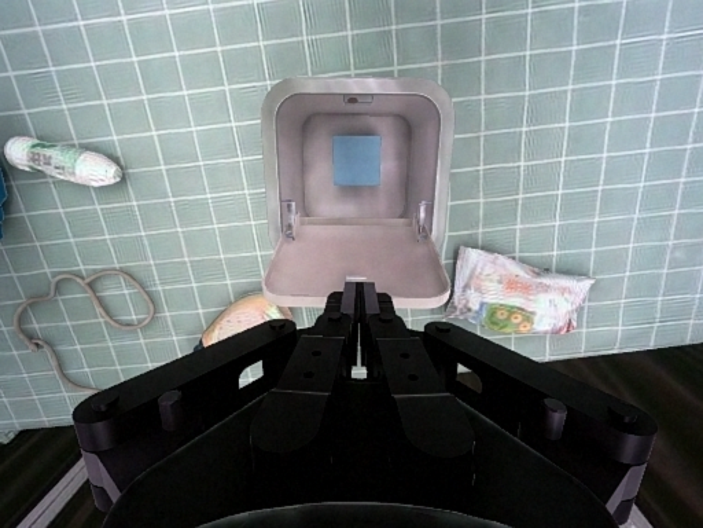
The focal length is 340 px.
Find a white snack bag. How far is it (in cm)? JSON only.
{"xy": [538, 293], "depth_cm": 42.4}
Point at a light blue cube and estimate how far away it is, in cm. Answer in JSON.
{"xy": [359, 161], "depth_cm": 36.5}
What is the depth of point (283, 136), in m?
0.32
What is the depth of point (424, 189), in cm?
33.8
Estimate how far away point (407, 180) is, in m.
0.42
